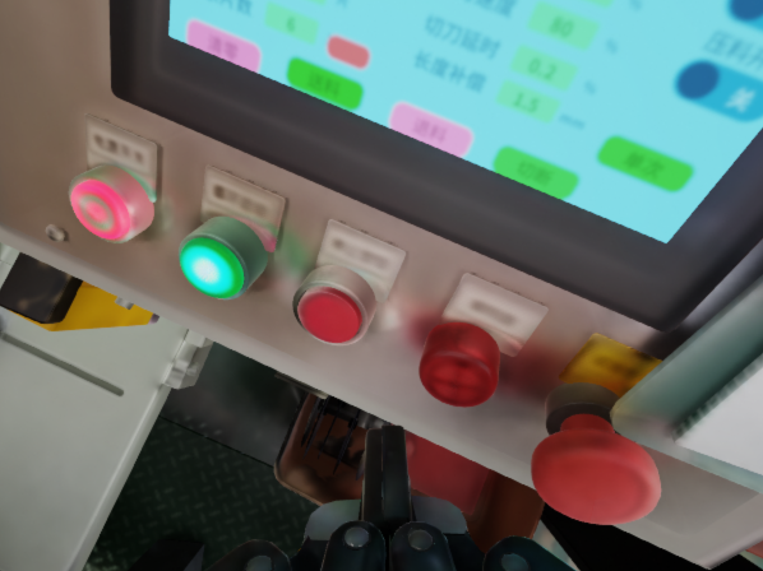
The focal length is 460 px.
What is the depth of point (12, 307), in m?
0.23
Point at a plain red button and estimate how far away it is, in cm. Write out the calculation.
Position in the image: (345, 316)
Opposite edges: (300, 300), (358, 329)
Apparent span = sqrt((358 - 300)^2 + (329 - 300)^2) = 65 px
Real span ≈ 2.4 cm
Distance from the camera = focal length * real span / apparent span = 460 * 2.4 / 65 = 17.0 cm
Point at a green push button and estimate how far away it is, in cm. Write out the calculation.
Position in the image: (213, 270)
Opposite edges: (187, 243), (236, 293)
Apparent span = sqrt((236 - 187)^2 + (293 - 243)^2) = 70 px
Real span ≈ 2.5 cm
Distance from the camera = focal length * real span / apparent span = 460 * 2.5 / 70 = 16.4 cm
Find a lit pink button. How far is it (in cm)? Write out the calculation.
Position in the image: (112, 217)
Opposite edges: (84, 182), (117, 237)
Apparent span = sqrt((117 - 84)^2 + (237 - 182)^2) = 64 px
Real span ≈ 2.4 cm
Distance from the camera = focal length * real span / apparent span = 460 * 2.4 / 64 = 17.2 cm
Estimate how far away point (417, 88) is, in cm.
12.6
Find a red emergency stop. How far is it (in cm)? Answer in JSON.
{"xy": [593, 479], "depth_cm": 14.3}
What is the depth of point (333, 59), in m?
0.13
